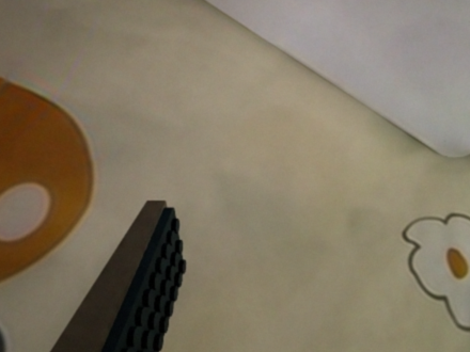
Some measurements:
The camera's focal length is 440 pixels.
Compared with the jaws, is the surface at [447, 64] on the left or the right?

Right

fingertips to the surface at [447, 64], forward component along the tool axis only? (Unit: inches) A rough figure will do.

Roughly 10 inches

Robot self-check: advance 20 inches in gripper direction; still short of the surface at [335, 83]?

No

